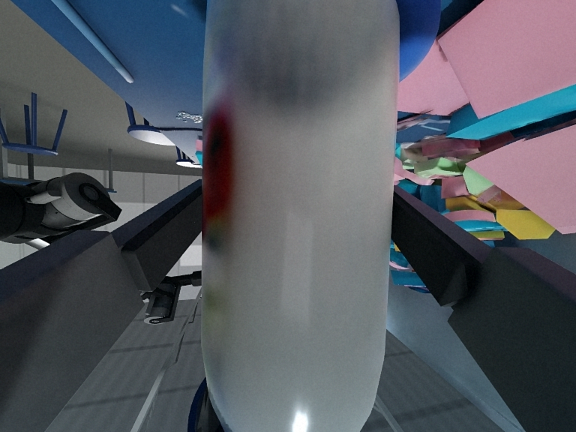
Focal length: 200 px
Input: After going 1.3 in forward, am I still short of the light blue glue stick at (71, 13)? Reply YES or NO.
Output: YES
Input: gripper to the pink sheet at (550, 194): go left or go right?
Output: right
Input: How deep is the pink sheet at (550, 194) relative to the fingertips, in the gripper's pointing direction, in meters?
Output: around 0.151 m
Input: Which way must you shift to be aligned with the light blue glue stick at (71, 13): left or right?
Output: left
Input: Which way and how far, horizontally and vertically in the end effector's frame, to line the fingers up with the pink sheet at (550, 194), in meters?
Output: right by 0.292 m, down by 0.053 m
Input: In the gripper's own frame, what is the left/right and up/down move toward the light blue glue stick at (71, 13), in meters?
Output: left by 0.134 m, up by 0.082 m
